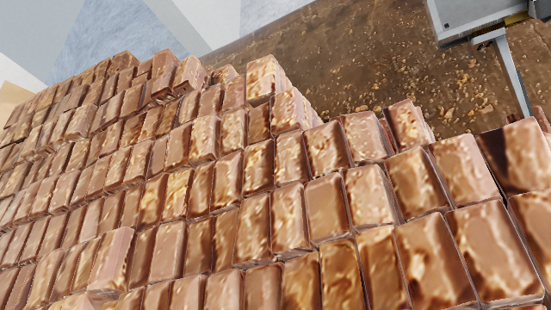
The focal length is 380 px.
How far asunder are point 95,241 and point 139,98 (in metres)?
0.196

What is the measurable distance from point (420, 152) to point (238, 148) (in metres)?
0.161

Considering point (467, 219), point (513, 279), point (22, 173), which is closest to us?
point (513, 279)

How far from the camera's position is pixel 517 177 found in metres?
0.223

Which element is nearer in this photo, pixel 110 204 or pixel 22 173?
pixel 110 204

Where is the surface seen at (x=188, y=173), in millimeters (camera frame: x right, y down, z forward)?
(-81, 17, 357)

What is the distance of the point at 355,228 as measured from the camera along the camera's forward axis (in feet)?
0.812

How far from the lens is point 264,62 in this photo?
40.4 centimetres

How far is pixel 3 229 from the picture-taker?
468mm

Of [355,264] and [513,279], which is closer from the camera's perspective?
[513,279]

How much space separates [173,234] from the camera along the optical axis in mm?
325

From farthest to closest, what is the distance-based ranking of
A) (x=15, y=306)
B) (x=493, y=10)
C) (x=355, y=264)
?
1. (x=15, y=306)
2. (x=493, y=10)
3. (x=355, y=264)

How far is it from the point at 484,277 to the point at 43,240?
0.432 metres

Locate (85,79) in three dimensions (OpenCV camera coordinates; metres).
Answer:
(-0.298, -0.118, 0.596)

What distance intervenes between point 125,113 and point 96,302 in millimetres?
234

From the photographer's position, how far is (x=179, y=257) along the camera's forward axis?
31.4 cm

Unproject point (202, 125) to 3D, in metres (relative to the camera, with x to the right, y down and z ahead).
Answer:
(-0.072, -0.029, 0.376)

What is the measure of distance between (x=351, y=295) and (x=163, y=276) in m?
0.156

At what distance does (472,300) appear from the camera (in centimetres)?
19.2

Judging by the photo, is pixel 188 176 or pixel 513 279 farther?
pixel 188 176

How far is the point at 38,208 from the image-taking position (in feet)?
1.466

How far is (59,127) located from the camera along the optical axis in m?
0.518

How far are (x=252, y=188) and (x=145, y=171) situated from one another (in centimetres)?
14.3
